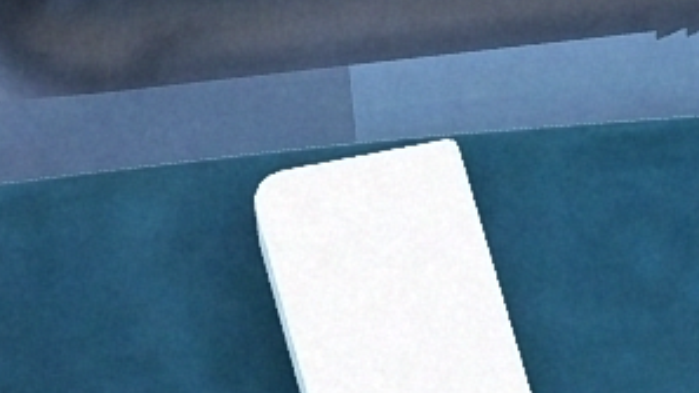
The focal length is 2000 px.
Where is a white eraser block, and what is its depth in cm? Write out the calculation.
Location: (387, 260)
Opposite edges: (294, 370), (505, 312)
Size in pixels = √((505 - 294)² + (370 - 312)²) = 219 px
Real size ≈ 3.1 cm
Depth = focal length · real size / size in pixels = 2000 · 3.1 / 219 = 28.3 cm
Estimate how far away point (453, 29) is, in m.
0.52
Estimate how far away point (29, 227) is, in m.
0.31
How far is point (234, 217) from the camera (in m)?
0.31
